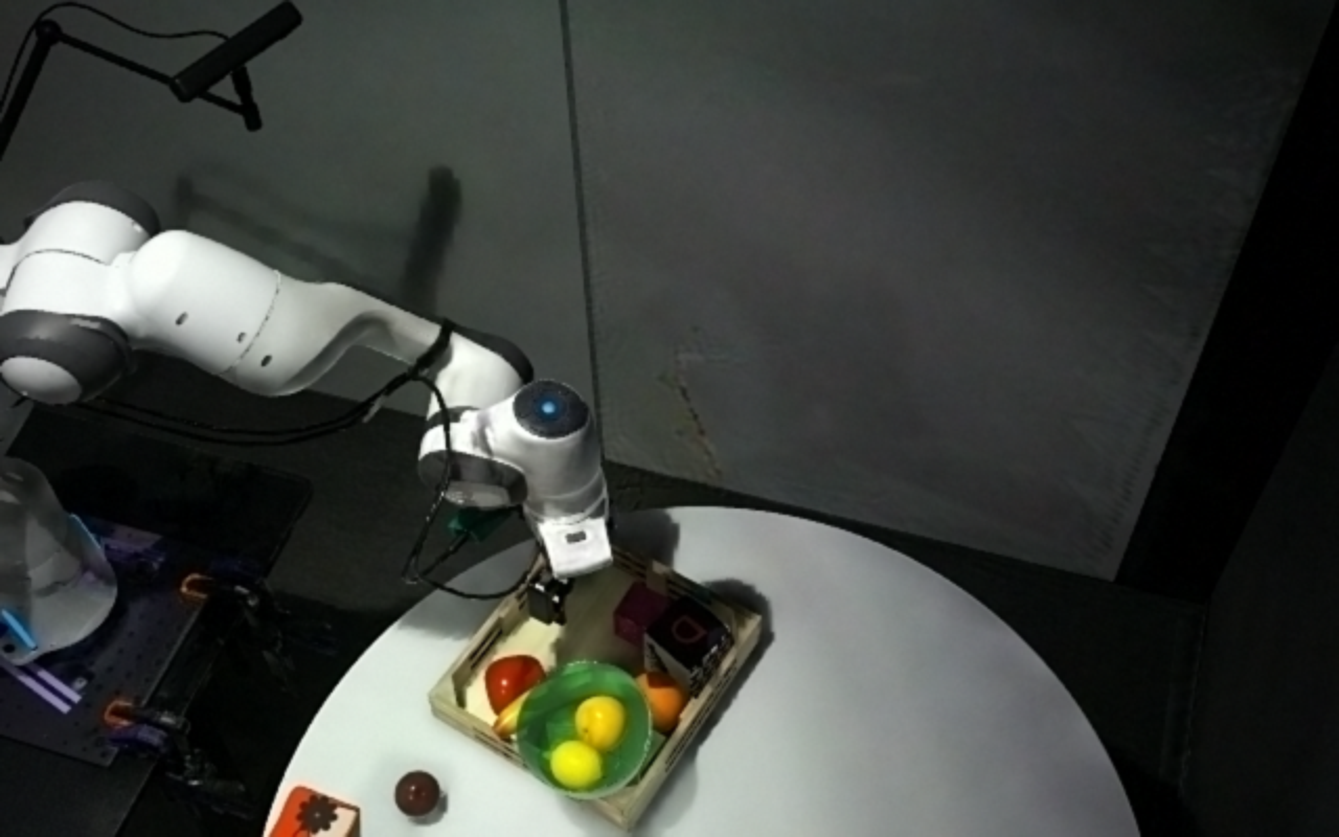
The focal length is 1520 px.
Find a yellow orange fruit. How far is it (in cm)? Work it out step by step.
Position in the image: (601, 727)
Edge pixels: (601, 697), (601, 751)
Size in the image = 751 - 697 = 54 px
Physical size ~ 5.9 cm
Depth = focal length * physical size / size in the image = 1520 * 5.9 / 54 = 166.1 cm
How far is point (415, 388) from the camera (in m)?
2.966
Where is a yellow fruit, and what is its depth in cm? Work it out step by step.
Position in the image: (576, 760)
Edge pixels: (550, 765), (604, 765)
Size in the image = 604 - 550 = 54 px
Physical size ~ 6.0 cm
Depth = focal length * physical size / size in the image = 1520 * 6.0 / 54 = 168.9 cm
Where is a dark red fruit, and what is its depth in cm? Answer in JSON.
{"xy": [413, 800], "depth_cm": 171.0}
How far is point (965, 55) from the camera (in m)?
2.002
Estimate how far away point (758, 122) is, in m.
2.194
